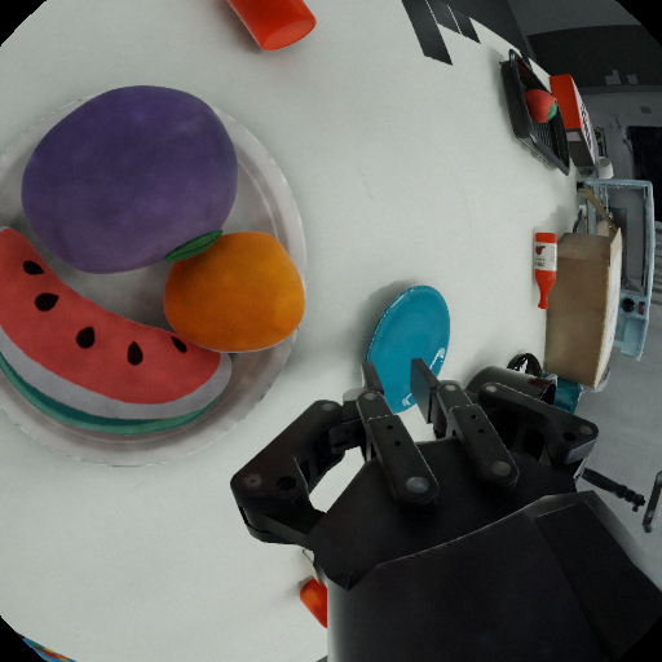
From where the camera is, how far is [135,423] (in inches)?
3.80

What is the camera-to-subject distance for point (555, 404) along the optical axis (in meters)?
0.419

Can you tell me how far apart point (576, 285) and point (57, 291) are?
55.5cm

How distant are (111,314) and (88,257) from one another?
3.3 centimetres

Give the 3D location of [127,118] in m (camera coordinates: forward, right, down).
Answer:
(0.053, -0.055, -0.057)

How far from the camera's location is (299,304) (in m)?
0.114

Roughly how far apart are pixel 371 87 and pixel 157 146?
176mm

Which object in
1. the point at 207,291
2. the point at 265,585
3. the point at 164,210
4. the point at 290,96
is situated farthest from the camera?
the point at 265,585

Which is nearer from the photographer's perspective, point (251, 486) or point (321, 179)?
point (251, 486)

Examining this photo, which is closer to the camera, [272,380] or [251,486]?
[251,486]

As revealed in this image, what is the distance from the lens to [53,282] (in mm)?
79

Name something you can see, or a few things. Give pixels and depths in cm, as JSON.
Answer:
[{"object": "red bottle", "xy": [543, 247], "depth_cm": 32.9}, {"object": "purple stuffed fruit", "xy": [153, 171], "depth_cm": 6.2}, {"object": "brown cardboard box", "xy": [583, 265], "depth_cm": 32.8}, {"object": "toy orange", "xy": [252, 273], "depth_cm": 10.0}, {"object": "black tray", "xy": [539, 136], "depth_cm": 32.5}]

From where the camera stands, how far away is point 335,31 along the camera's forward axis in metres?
0.136

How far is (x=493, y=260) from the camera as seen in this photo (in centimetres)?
28.3

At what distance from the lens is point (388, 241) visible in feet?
0.646

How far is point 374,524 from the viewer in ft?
0.213

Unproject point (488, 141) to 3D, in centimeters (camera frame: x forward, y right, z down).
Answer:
(24.8, 16.9, -20.4)

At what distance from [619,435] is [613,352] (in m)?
0.586
